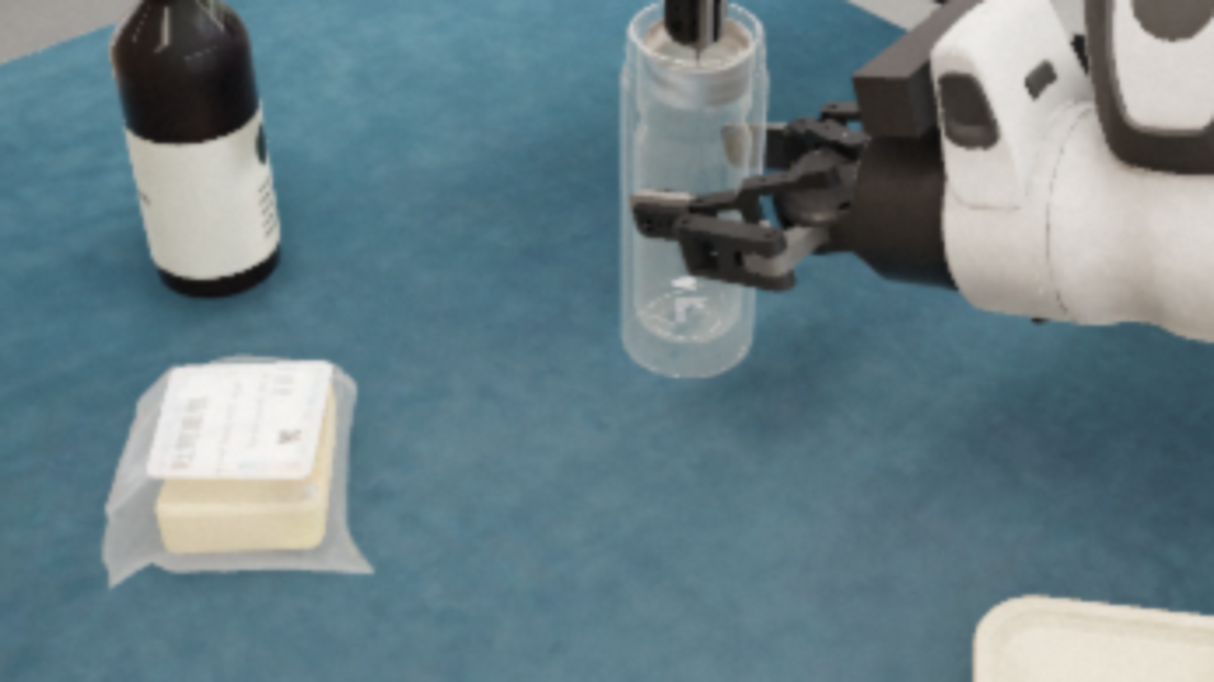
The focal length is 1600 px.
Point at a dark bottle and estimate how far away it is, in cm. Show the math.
Location: (180, 106)
Edges: (129, 154), (265, 132)
Span in pixels = √((265 − 129)² + (154 − 132)²) = 138 px
True span ≈ 6.4 cm
Distance = focal length × true span ÷ span in pixels = 1600 × 6.4 ÷ 138 = 74.2 cm
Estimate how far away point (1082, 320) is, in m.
0.62
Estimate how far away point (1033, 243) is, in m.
0.61
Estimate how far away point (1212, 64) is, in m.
0.54
